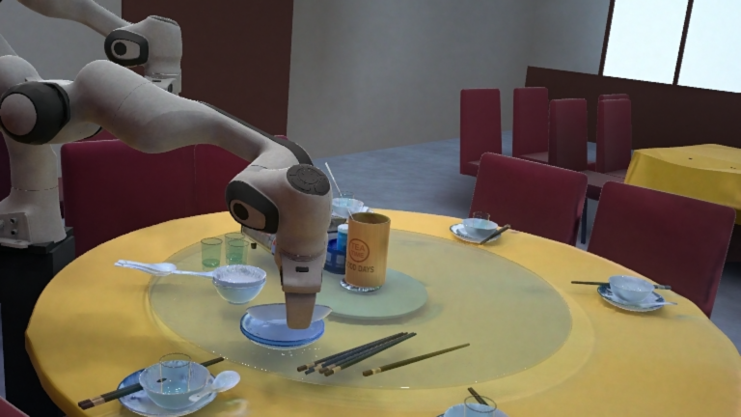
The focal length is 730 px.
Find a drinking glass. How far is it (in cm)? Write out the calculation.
Position in the image: (174, 380)
Edges: (160, 373), (190, 373)
Size in pixels = 190 − 160 = 30 px
Actual size ≈ 4.7 cm
Depth = focal length × actual size ÷ size in pixels = 730 × 4.7 ÷ 30 = 114.4 cm
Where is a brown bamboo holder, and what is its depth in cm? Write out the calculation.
Position in the image: (364, 234)
Edges: (365, 286), (370, 212)
Size in pixels = √((370 − 365)² + (286 − 212)²) = 74 px
Actual size ≈ 18.2 cm
Depth = focal length × actual size ÷ size in pixels = 730 × 18.2 ÷ 74 = 179.5 cm
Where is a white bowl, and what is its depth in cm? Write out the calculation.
Position in the image: (230, 275)
Edges: (213, 276), (265, 276)
Size in pixels = 265 − 213 = 52 px
Actual size ≈ 11.0 cm
Depth = focal length × actual size ÷ size in pixels = 730 × 11.0 ÷ 52 = 154.4 cm
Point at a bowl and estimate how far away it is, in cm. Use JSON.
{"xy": [178, 404], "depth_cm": 117.5}
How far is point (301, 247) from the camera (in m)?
1.189
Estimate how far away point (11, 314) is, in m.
1.917
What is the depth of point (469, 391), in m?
1.301
